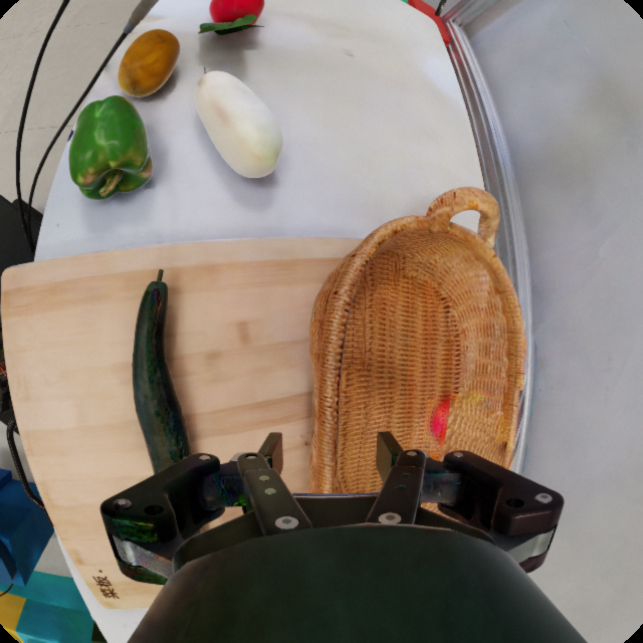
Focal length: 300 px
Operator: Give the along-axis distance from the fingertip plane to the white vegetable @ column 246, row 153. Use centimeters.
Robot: 5.4 cm
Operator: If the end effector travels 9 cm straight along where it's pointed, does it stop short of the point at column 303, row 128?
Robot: Yes
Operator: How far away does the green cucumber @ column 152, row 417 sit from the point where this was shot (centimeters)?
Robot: 18.4 cm
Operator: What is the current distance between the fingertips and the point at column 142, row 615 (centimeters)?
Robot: 34.7 cm
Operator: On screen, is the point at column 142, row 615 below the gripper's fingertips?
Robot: Yes
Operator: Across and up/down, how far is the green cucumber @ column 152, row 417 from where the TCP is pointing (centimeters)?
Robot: Left: 12.3 cm, up: 0.5 cm
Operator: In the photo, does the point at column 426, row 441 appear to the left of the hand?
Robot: No
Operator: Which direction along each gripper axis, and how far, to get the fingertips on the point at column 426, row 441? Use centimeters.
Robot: Right: 11.8 cm, down: 6.0 cm, forward: 16.0 cm
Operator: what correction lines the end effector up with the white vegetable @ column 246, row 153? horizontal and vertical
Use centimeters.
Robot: Left: 6.8 cm, up: 21.8 cm
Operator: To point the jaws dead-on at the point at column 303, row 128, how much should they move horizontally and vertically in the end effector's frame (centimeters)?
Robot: Left: 2.5 cm, up: 30.4 cm
